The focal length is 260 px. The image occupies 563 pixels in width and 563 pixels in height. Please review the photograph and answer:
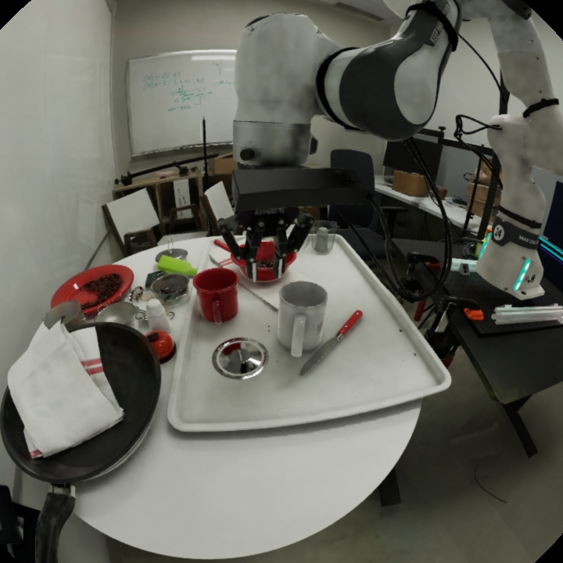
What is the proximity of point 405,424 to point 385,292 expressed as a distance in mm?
321

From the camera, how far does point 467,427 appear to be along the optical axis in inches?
36.03

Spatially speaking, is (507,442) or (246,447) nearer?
(246,447)

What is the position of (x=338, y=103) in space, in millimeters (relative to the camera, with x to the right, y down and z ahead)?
(57, -175, 211)

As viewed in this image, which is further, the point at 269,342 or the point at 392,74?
the point at 269,342

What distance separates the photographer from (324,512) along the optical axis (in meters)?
0.216

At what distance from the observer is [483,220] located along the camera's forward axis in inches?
25.70

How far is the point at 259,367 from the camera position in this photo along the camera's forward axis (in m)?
0.412

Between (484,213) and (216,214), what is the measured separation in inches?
56.77

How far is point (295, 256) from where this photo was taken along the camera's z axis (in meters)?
0.630

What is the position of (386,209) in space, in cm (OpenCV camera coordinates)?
(75.0, -51.7, 170.7)

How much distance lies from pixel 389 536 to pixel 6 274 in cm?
149.3

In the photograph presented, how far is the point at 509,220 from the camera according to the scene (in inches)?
15.26

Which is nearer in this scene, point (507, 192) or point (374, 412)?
point (374, 412)

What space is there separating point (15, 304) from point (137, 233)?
0.957 m

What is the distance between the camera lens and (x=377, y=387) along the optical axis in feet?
1.227

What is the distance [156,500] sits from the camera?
21.0 cm
